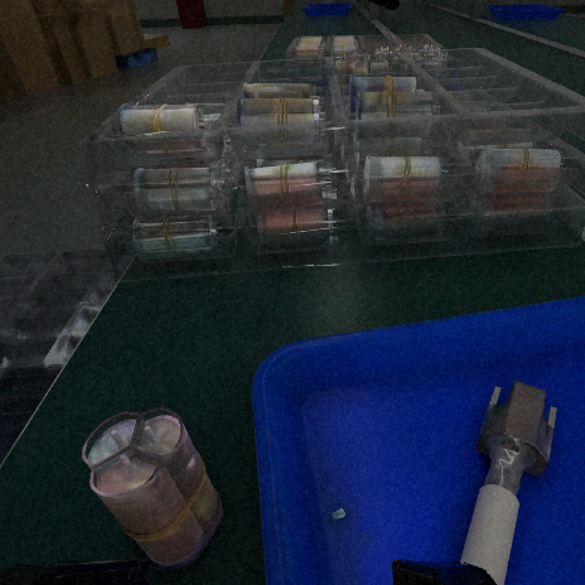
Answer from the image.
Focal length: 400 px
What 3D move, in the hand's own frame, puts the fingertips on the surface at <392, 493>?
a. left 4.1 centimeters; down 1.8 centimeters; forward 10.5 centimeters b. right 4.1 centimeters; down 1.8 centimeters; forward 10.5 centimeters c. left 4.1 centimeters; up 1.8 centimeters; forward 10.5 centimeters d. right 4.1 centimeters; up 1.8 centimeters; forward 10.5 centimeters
b. right 4.1 centimeters; down 1.8 centimeters; forward 10.5 centimeters
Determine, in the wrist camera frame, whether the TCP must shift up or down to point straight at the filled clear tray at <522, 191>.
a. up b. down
a. up
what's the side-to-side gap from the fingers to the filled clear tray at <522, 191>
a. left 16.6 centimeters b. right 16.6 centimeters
b. right 16.6 centimeters
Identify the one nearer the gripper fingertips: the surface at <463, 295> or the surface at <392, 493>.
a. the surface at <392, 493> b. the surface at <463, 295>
a. the surface at <392, 493>
